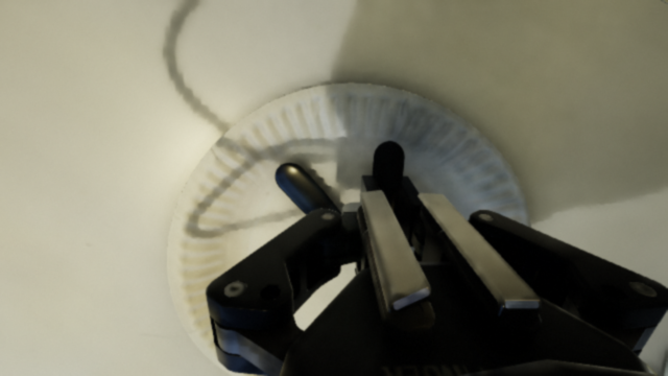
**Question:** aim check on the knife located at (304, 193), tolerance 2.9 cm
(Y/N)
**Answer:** N

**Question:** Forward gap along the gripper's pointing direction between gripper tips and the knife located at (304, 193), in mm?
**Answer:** 12

